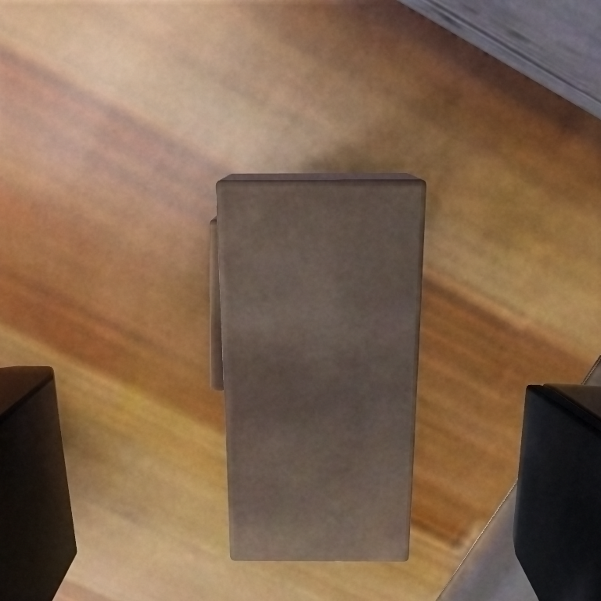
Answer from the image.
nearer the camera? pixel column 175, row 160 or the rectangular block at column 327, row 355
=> The nearer one is the rectangular block at column 327, row 355.
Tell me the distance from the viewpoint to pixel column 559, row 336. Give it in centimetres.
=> Estimated at 15.4 cm.
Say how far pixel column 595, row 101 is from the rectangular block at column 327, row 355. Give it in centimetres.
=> My estimate is 8.3 cm.
